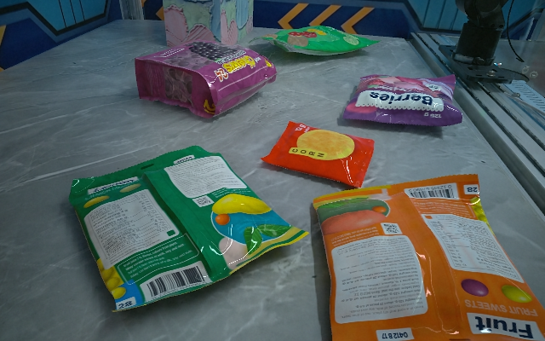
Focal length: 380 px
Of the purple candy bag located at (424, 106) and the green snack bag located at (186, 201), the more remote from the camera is the purple candy bag.
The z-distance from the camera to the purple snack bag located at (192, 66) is 0.462 m.
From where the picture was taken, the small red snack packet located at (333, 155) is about 0.378 m away.
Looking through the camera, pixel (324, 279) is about 0.267 m away.
